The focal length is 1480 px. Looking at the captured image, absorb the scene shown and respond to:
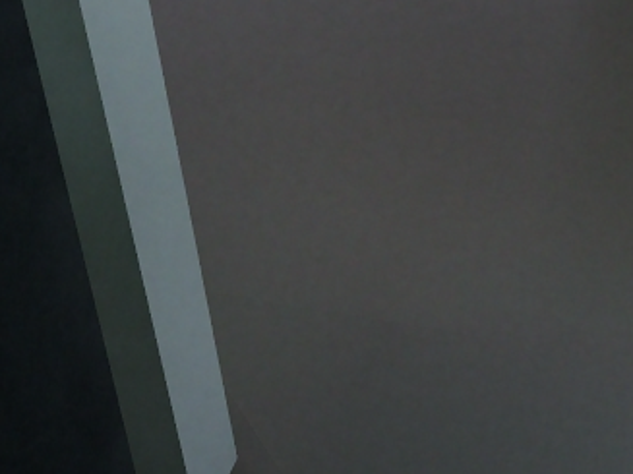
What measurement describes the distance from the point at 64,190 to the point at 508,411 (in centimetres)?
99.7

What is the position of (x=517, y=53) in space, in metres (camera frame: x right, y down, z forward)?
(0.282, -0.258, 2.083)

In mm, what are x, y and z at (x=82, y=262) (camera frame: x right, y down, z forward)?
(-103, 11, 653)

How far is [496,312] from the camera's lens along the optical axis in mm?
1674

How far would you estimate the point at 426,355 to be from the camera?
1.632 m

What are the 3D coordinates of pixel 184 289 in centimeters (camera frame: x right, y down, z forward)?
(-12.0, 4.8, 134.9)

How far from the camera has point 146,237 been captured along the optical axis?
49.44 inches

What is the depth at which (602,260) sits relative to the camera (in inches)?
67.93

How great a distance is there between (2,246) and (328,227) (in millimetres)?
1244

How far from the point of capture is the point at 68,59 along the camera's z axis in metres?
1.131

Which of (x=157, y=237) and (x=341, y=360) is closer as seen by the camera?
(x=157, y=237)

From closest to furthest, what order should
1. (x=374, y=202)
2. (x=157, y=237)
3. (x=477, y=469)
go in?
1. (x=157, y=237)
2. (x=477, y=469)
3. (x=374, y=202)

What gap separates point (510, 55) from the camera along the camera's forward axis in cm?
208.1

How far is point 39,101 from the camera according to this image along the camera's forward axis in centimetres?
59.7

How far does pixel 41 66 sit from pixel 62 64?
0.065 feet

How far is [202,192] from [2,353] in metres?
1.308

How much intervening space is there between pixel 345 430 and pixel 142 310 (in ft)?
1.158

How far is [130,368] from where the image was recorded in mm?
1343

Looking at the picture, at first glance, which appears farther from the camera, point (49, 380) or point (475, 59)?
point (475, 59)

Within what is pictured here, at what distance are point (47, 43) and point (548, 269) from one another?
2.564 ft

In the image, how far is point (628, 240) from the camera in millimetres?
1748

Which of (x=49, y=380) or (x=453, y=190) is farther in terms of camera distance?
(x=453, y=190)

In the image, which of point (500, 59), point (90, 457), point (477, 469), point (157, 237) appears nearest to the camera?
point (90, 457)
